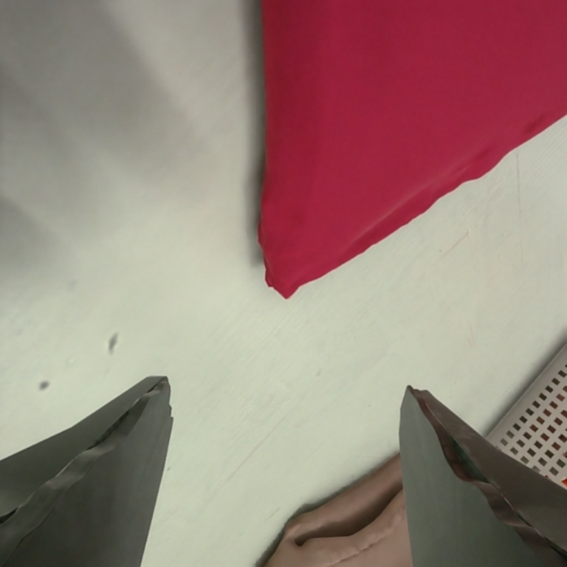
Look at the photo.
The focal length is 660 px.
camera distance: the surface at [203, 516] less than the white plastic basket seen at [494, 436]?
yes
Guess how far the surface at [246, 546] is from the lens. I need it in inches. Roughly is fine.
15 inches
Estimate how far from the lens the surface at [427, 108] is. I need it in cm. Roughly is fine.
19 centimeters
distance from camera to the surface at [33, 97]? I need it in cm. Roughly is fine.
13 centimeters
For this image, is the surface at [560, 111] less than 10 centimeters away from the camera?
no
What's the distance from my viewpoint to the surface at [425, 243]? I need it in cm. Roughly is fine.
30 centimeters
